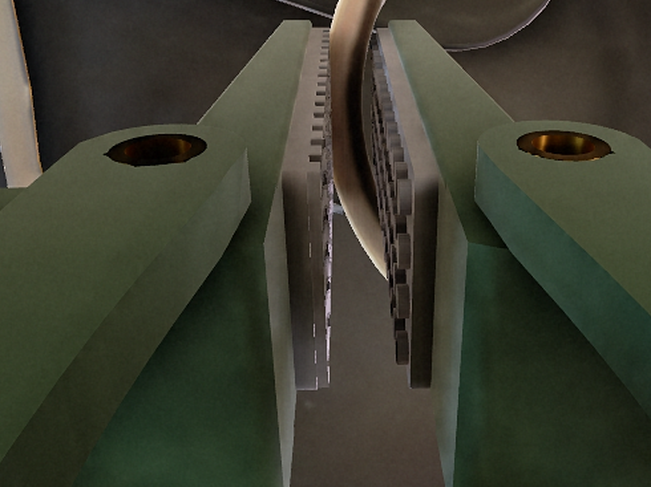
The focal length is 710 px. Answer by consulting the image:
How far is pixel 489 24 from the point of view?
6.71 inches

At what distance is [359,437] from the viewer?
0.209 m

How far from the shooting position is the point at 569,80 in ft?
0.634

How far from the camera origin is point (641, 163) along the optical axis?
4.1cm

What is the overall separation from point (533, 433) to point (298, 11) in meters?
0.164

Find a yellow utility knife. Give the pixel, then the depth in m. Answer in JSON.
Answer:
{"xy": [1, 47], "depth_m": 0.188}

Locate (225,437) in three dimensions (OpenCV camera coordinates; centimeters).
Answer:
(-0.7, 1.3, 4.9)

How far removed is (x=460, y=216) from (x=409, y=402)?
169 mm

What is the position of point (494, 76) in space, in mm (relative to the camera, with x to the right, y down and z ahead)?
(47, -47, 194)

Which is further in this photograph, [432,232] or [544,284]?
[432,232]

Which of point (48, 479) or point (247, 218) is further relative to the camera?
point (247, 218)

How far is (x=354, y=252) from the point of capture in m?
0.201

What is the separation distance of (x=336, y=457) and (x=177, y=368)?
0.173 metres

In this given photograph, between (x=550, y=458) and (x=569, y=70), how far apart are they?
16.6cm

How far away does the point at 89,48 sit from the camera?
7.67 inches

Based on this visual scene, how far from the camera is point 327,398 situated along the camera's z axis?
207 mm

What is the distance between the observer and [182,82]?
0.196 metres
